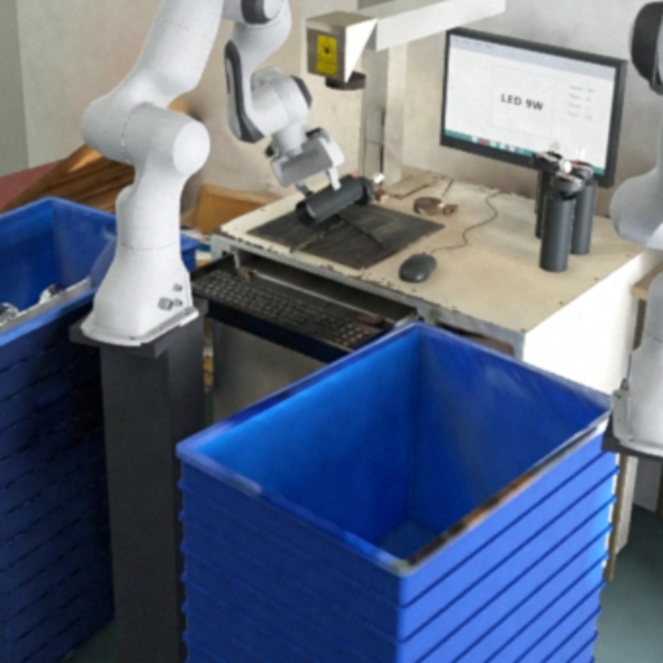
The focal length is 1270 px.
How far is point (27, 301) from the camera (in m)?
2.943
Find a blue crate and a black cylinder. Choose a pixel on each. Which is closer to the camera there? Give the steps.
Blue crate: at (357, 508), depth: about 240.5 cm
Black cylinder: at (311, 205), depth: about 274.5 cm
Depths: 240.5 < 274.5
Closer: blue crate
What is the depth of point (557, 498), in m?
2.050
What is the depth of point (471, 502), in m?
2.437
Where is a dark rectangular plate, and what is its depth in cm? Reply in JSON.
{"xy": [401, 233], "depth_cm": 276.2}
